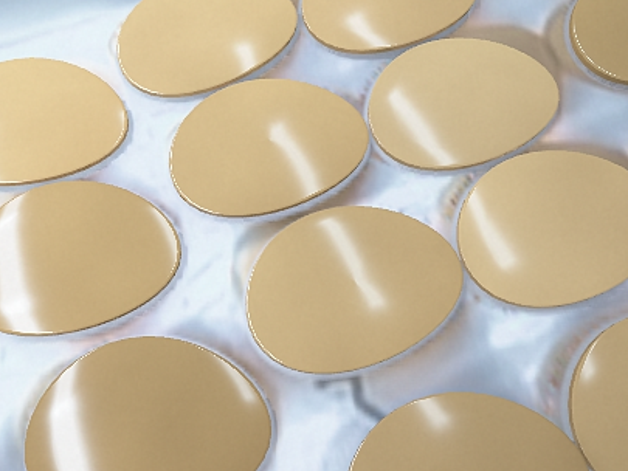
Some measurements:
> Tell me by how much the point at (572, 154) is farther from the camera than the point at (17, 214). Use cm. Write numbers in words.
Two centimetres.
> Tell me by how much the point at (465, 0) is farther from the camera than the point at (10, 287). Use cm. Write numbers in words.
Five centimetres.
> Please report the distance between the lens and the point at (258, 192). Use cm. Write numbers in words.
Thirteen centimetres.
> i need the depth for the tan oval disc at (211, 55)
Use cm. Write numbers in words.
Fourteen centimetres.
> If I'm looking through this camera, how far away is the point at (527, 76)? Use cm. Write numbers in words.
Fifteen centimetres.
